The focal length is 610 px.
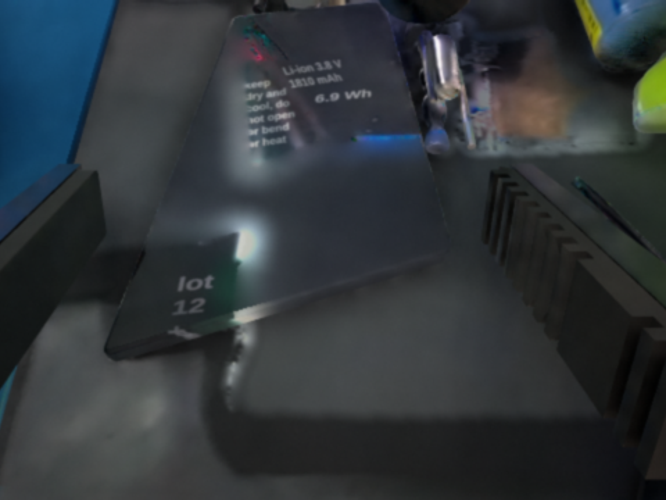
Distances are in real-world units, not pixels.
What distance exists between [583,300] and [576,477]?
4.3 cm

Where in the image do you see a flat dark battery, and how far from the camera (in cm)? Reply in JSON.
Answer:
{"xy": [344, 138], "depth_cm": 11.9}

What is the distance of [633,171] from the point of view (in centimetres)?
12.5

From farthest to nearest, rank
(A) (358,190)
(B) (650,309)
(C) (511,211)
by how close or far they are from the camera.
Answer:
(A) (358,190) → (C) (511,211) → (B) (650,309)

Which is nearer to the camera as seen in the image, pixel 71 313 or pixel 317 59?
pixel 71 313

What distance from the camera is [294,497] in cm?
9.2

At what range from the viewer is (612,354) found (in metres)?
0.06

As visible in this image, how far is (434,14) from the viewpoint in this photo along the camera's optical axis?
0.12 metres

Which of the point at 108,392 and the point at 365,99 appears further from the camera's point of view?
the point at 365,99

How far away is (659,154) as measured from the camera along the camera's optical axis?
128 mm

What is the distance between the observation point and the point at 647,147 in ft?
0.42

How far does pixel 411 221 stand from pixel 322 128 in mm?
26

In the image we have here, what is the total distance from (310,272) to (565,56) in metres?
0.08

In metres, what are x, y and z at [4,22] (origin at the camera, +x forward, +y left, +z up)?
(0.133, 0.074, 0.051)

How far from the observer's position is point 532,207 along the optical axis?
0.272 ft

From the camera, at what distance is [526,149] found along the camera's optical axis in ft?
0.41

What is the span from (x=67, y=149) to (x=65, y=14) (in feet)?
0.13

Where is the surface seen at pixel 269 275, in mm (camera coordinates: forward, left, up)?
(104, 11, -4)

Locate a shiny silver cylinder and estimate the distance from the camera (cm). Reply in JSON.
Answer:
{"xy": [447, 78], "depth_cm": 11.8}
